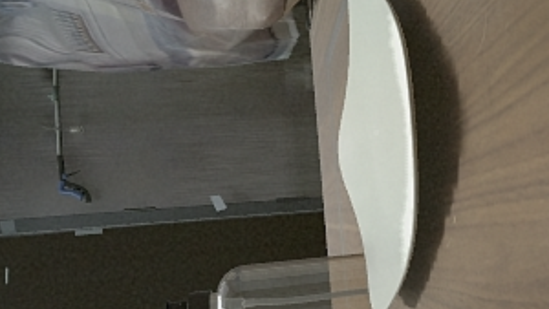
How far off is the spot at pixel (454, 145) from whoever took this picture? The spot at pixel (454, 145) lies at roughly 22.9 cm from the camera.
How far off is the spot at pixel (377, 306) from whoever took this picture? The spot at pixel (377, 306) lies at roughly 33.4 cm from the camera.
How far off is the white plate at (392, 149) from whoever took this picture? The white plate at (392, 149) lies at roughly 33.5 cm from the camera.
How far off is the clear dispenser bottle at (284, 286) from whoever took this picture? The clear dispenser bottle at (284, 286) lies at roughly 41.1 cm from the camera.
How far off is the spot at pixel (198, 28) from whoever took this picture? The spot at pixel (198, 28) lies at roughly 87.7 cm from the camera.
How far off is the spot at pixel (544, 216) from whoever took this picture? The spot at pixel (544, 216) lies at roughly 14.9 cm from the camera.
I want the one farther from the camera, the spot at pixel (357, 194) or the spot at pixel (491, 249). As for the spot at pixel (357, 194) and the spot at pixel (491, 249), the farther away is the spot at pixel (357, 194).
